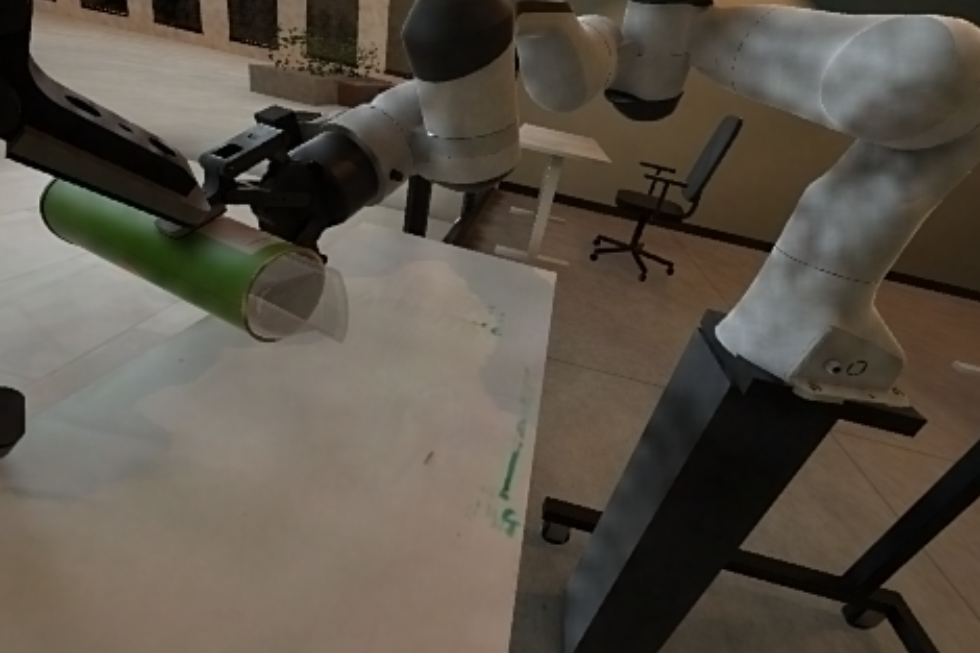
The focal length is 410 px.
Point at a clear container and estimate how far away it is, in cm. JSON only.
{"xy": [322, 303], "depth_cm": 28.1}
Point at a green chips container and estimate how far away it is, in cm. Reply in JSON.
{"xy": [207, 255], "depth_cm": 26.2}
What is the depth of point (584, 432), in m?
1.443
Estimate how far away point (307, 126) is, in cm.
39.1
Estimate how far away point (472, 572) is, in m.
0.290
